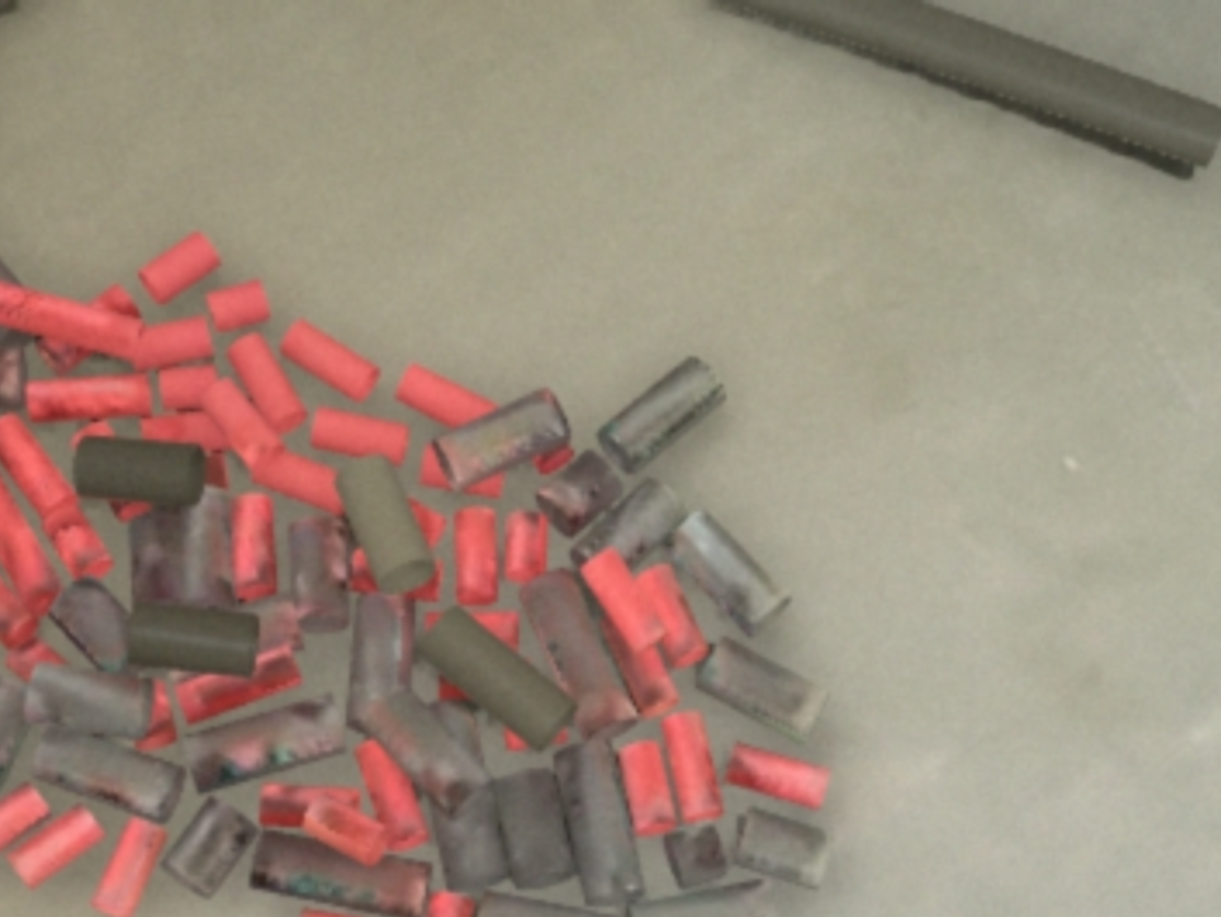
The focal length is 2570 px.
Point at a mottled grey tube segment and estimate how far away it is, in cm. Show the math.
Location: (143, 797)
Endpoints: (38, 747), (179, 798)
Size in pixels = sqrt((179 - 38)**2 + (798 - 747)**2) = 150 px
Physical size ~ 2.8 cm
Distance from the camera = focal length * physical size / size in pixels = 2570 * 2.8 / 150 = 48.0 cm
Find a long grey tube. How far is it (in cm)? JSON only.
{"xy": [1198, 140], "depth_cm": 51.2}
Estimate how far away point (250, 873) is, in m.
0.465
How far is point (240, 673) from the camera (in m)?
0.467
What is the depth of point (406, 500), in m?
0.479
